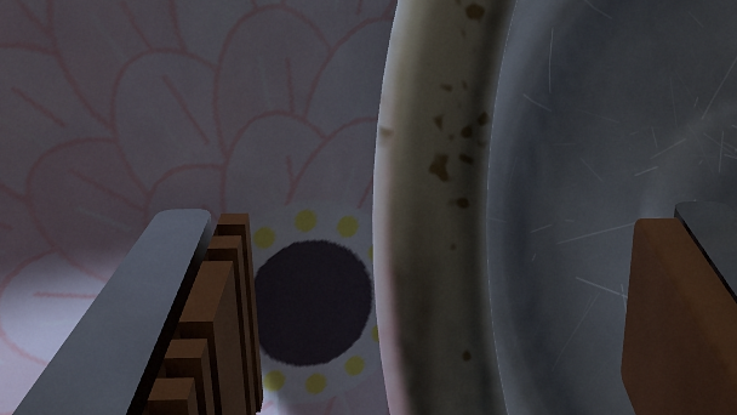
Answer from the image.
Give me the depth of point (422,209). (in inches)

3.7 inches

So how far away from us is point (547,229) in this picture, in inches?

6.3 inches

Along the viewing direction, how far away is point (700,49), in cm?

17.3 centimetres

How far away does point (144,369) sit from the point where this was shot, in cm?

5.3 centimetres

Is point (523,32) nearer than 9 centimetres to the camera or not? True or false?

False

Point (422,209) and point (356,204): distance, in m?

0.067 metres

